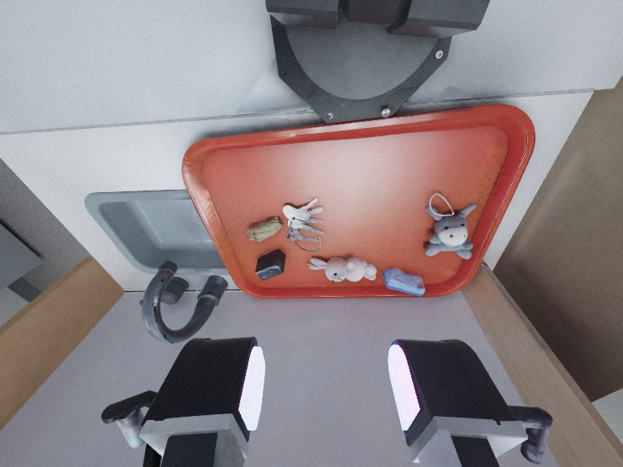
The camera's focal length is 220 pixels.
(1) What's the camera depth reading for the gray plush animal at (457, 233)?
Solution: I'd say 276 millimetres.
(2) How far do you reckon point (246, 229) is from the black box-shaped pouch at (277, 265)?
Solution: My estimate is 75 millimetres.
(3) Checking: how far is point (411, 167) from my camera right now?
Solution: Around 267 millimetres.
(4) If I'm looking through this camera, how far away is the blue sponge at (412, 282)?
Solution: Looks like 360 millimetres.
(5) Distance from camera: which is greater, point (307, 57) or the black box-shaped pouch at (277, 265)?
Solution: Looks like the black box-shaped pouch at (277, 265).
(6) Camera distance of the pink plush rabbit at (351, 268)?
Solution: I'd estimate 348 millimetres.
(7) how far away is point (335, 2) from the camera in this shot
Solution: Depth: 100 millimetres.
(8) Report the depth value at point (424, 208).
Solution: Close to 300 millimetres.
